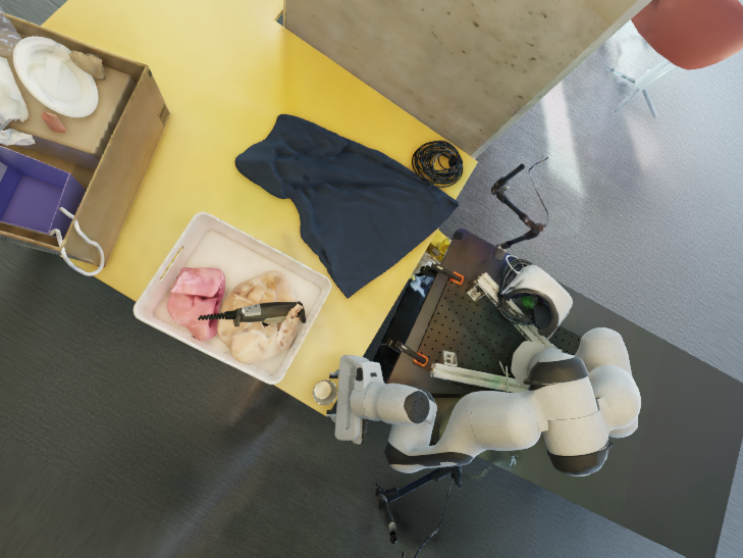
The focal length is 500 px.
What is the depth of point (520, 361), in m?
1.488
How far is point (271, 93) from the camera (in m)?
1.511
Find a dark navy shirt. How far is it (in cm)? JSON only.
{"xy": [376, 200], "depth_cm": 151.7}
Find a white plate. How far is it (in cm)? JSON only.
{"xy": [51, 59], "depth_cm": 114.5}
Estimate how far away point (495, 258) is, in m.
1.592
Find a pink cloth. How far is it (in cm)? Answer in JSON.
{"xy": [192, 302], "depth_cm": 128.1}
